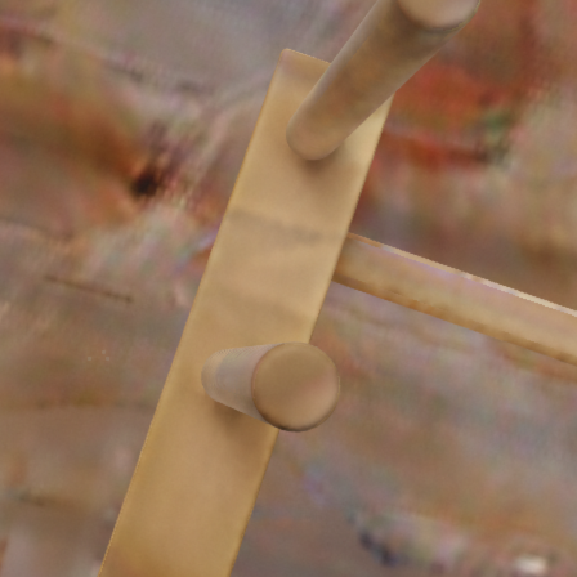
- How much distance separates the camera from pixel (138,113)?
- About 30.3 cm.
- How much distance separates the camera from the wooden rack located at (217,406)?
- About 22.2 cm.
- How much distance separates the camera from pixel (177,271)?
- About 30.2 cm.
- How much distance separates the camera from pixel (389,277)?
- About 22.9 cm.
